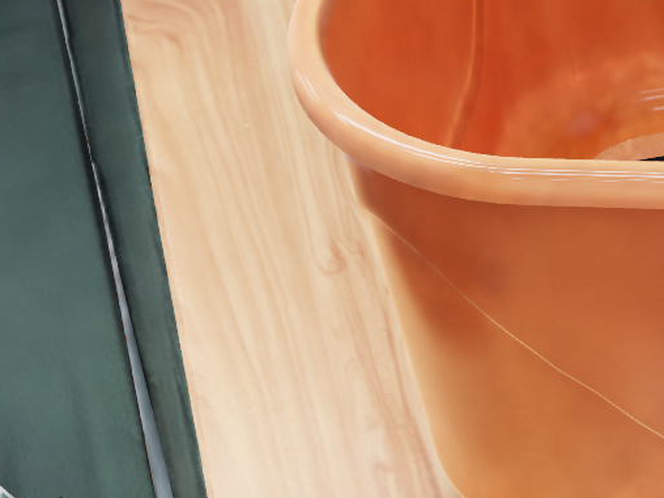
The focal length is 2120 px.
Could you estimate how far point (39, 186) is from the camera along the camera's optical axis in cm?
80.1

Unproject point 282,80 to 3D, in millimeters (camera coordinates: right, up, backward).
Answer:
(-19, 66, -838)

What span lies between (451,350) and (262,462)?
129 millimetres

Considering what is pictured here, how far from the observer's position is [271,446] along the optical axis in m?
0.680

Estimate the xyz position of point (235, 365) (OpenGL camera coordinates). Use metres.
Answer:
(-0.032, -0.039, -0.713)

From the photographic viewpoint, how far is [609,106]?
0.778m

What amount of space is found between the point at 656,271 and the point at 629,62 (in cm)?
27.5

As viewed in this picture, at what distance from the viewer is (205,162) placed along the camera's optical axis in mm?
804

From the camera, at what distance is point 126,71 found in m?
0.880

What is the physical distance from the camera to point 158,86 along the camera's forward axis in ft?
2.783

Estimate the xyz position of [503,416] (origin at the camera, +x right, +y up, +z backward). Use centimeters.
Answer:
(4.7, -4.5, -57.2)

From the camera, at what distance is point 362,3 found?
59.2cm

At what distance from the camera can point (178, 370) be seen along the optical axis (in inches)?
28.83

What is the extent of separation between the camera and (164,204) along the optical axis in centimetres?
78.8

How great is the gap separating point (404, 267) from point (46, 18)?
1.228 ft
